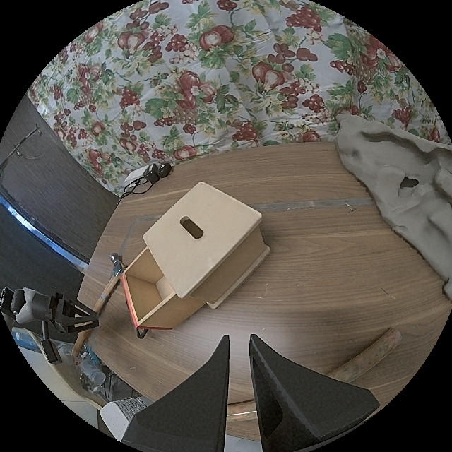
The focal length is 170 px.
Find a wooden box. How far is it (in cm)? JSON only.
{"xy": [217, 234], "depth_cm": 21.5}
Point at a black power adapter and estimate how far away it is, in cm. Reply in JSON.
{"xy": [152, 170], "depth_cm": 57.1}
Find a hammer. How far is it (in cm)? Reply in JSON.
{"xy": [119, 268], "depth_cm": 37.4}
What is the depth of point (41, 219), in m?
0.831
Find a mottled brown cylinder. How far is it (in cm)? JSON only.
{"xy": [351, 365], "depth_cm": 12.1}
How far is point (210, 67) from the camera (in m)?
0.287
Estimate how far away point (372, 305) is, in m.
0.171
